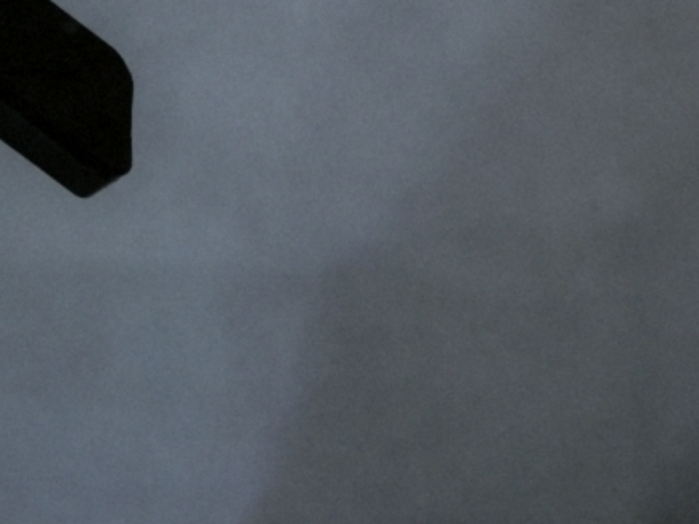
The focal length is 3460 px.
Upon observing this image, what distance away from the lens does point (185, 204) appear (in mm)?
492

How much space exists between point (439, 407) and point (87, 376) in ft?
0.162

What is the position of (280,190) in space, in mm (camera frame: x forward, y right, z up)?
(493, -10, 10)

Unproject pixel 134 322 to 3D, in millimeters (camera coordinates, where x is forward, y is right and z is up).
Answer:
(486, -30, -8)

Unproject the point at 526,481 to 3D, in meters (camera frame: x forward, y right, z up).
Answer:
(0.480, 0.024, -0.030)

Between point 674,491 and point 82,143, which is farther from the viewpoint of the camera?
point 674,491

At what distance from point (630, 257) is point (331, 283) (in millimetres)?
43

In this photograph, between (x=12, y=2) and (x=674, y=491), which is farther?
(x=674, y=491)

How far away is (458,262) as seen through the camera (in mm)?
490

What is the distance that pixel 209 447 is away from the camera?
1.575 feet

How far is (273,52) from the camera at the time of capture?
500 millimetres

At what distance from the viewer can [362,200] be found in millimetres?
493

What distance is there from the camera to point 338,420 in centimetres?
48.2

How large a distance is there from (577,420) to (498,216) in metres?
0.032

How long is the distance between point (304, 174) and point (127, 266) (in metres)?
0.029

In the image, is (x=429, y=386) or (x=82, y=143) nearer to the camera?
(x=82, y=143)

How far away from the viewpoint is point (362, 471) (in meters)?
0.479

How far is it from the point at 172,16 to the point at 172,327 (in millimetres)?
48

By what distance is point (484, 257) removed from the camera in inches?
19.31

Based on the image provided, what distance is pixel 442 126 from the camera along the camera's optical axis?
0.497m

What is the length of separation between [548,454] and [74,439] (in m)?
0.066
